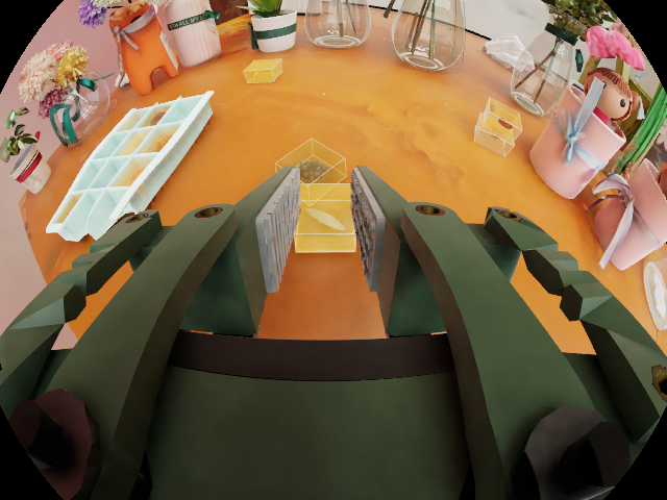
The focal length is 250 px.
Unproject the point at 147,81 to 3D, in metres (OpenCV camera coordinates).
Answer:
(-0.243, -0.220, 0.215)

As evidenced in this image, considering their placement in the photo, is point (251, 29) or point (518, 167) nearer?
point (518, 167)

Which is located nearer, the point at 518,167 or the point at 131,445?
the point at 131,445

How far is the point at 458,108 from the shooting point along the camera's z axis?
192 mm

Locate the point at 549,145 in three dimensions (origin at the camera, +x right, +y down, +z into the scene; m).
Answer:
(0.171, -0.083, 0.136)

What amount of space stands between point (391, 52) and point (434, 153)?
209 millimetres

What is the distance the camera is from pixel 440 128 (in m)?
0.17

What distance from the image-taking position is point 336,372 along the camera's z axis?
22 mm

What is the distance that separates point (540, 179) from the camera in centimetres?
15.6

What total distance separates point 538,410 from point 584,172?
22.0 cm

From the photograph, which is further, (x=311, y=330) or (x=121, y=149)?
(x=121, y=149)

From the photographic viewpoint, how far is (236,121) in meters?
0.18

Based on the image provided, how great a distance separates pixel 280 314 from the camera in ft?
0.37

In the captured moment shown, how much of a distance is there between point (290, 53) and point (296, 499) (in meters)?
0.36

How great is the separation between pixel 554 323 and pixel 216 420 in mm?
170

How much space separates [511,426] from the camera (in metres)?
0.01

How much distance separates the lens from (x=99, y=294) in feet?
0.37

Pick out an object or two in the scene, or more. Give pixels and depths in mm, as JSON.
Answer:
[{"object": "clear glass globe vase", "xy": [89, 106], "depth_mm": 170}, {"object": "transparent block", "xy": [328, 204], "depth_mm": 115}, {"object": "light blue tray", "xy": [100, 209], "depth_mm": 117}, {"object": "pink pot", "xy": [584, 115], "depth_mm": 91}]
